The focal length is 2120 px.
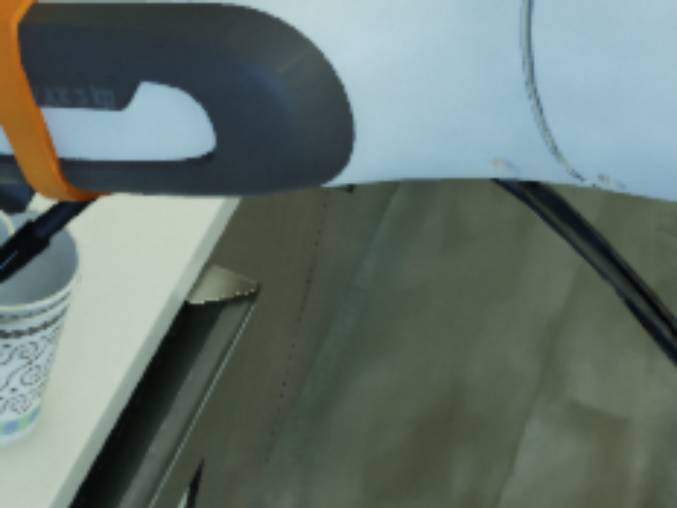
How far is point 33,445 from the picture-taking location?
1.22 metres

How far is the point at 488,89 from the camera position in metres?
0.56

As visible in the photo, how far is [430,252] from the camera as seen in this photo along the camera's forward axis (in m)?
2.75

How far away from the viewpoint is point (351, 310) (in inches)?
104.15

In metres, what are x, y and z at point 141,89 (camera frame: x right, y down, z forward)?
(-0.055, -0.046, 0.587)

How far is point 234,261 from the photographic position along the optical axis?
161.2cm

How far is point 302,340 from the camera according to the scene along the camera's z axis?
2.22 metres

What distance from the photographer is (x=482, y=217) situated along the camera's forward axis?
2.83 meters

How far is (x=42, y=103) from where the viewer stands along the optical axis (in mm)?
605

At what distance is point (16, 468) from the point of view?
1199 millimetres

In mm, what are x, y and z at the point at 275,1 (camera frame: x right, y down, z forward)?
(-17, -67, 567)

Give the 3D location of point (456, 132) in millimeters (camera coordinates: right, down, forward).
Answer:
(31, -32, 575)
